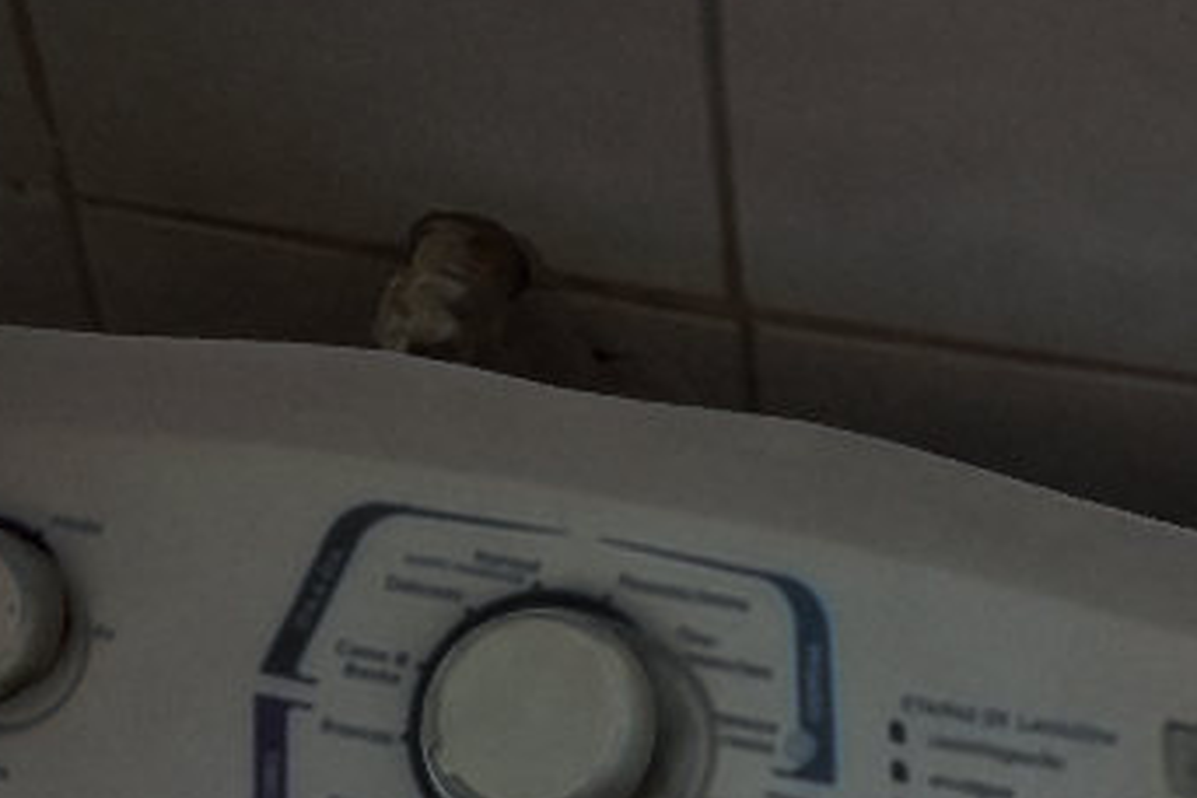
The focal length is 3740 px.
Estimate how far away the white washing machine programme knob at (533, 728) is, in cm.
92.7
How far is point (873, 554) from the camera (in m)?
0.92
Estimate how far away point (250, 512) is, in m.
0.97
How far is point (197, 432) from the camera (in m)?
0.97
